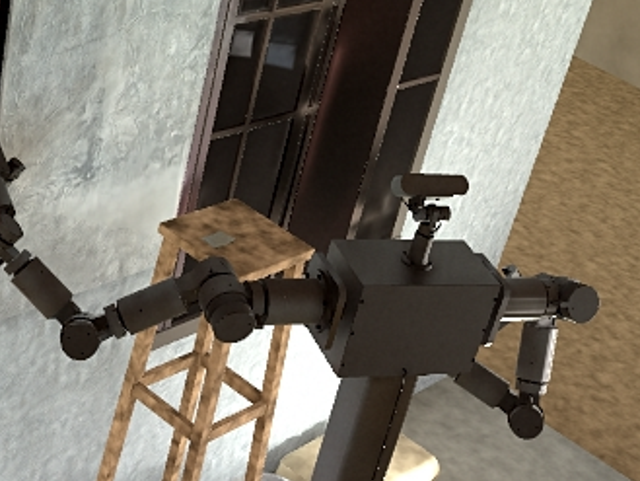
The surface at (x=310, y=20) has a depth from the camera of 374 cm.
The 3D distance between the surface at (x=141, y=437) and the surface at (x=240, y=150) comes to 97 cm.
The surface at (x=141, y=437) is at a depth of 410 cm.
